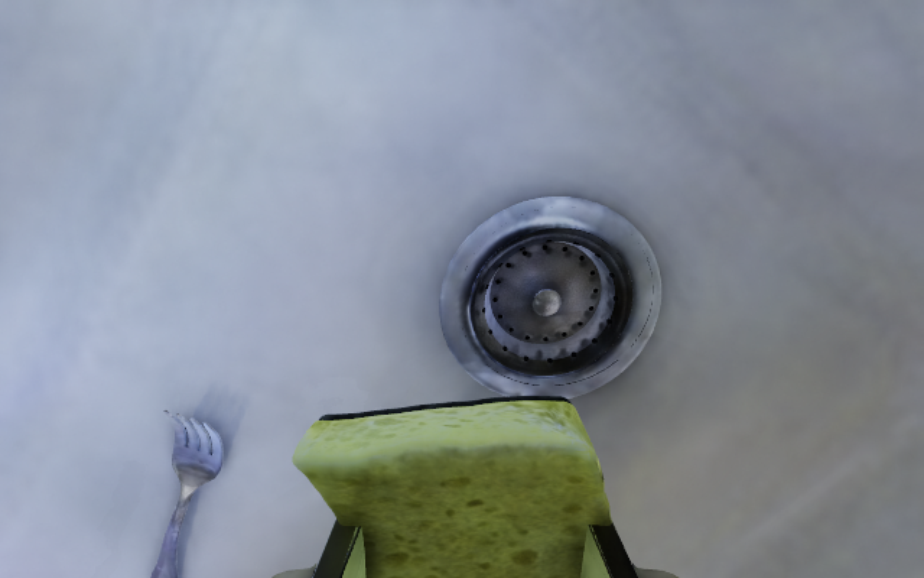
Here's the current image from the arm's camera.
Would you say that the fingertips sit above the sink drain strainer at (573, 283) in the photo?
no
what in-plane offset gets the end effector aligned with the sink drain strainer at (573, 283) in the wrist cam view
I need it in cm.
5.8 cm right, 4.5 cm up
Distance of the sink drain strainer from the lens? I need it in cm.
22.7 cm
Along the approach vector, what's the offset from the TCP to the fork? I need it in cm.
10.5 cm
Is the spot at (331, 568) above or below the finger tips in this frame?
below
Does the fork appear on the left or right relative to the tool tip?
left
